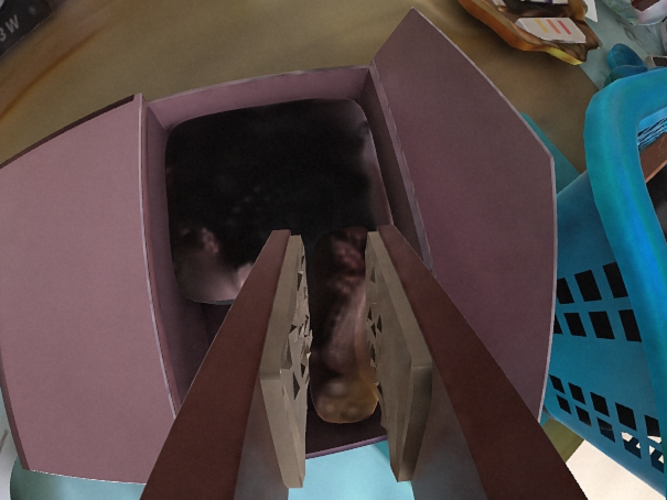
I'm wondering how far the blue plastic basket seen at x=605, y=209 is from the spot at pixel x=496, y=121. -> 3.8 centimetres
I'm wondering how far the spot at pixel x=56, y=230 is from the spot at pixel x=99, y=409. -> 7.0 centimetres
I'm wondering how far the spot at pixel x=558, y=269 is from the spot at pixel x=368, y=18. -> 20.5 centimetres
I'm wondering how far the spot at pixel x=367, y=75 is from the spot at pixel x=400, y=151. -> 4.0 centimetres
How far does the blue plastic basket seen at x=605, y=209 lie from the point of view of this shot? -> 6.2 centimetres
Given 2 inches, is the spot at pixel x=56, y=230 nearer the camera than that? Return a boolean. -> false
